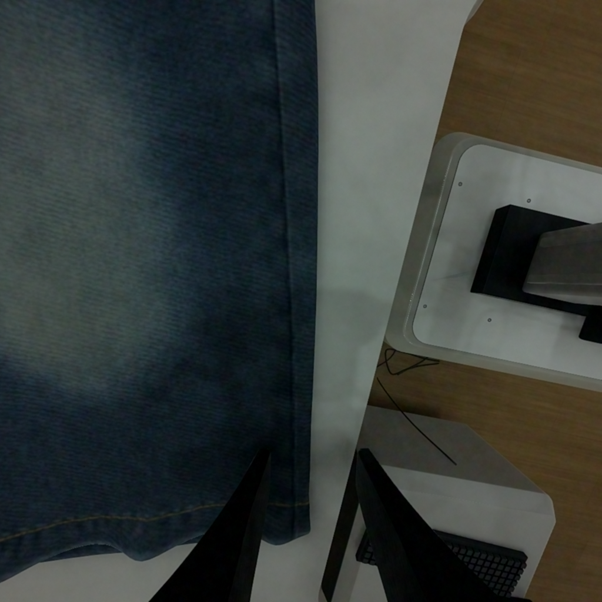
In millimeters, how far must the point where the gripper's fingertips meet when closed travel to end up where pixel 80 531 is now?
128

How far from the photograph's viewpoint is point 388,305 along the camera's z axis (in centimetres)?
9.8

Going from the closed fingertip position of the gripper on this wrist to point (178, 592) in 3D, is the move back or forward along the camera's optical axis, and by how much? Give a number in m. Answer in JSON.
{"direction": "back", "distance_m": 0.052}

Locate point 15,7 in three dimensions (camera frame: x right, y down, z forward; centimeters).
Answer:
(-10.5, -10.8, 7.2)

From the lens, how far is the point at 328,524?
0.368 ft

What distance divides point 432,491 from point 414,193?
28.79 inches

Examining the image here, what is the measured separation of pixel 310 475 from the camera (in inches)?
4.26

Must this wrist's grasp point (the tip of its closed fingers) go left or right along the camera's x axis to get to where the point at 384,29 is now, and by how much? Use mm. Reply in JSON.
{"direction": "right", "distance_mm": 29}

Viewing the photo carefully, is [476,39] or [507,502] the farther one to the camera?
[476,39]

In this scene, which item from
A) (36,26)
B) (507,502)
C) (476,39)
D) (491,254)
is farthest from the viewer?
(476,39)

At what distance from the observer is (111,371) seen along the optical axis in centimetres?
9.2

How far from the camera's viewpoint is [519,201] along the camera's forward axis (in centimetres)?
40.7

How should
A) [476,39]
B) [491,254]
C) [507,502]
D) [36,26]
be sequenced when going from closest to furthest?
[36,26] → [491,254] → [507,502] → [476,39]

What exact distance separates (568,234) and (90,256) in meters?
0.611

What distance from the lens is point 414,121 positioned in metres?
0.088

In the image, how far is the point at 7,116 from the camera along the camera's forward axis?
0.079 meters

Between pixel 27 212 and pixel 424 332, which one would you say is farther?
pixel 424 332

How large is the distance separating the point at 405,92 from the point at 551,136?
1.302 meters

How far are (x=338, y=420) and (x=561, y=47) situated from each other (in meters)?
1.547

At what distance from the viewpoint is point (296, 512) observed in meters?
0.102

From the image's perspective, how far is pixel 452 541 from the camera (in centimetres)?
49.5

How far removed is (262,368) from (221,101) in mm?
114

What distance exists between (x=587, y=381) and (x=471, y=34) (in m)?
1.217

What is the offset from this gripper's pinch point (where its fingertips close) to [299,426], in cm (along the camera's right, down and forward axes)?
(-0.7, -1.6, 0.5)

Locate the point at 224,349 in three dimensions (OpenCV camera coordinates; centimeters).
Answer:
(-3.7, 2.3, 9.3)

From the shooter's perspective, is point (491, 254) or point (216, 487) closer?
point (216, 487)

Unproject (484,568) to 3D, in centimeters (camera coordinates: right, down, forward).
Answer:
(46.8, 68.5, 49.8)
